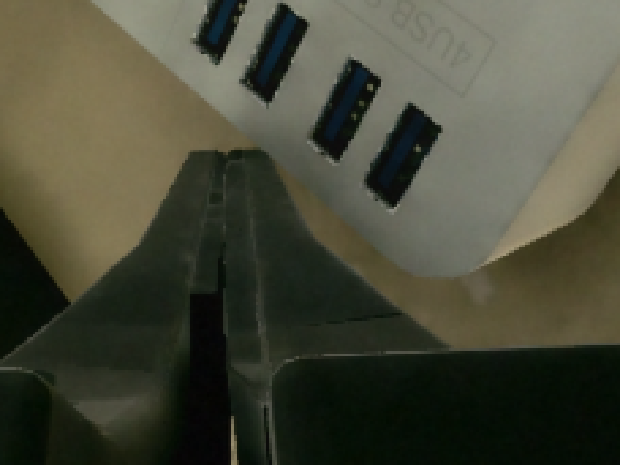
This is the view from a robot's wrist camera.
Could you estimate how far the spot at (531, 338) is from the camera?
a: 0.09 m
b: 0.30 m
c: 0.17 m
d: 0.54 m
c: 0.17 m

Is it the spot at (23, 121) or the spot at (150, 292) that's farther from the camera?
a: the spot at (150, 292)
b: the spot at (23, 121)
b: the spot at (23, 121)

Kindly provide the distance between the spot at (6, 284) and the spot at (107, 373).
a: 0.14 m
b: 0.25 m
a: 0.14 m

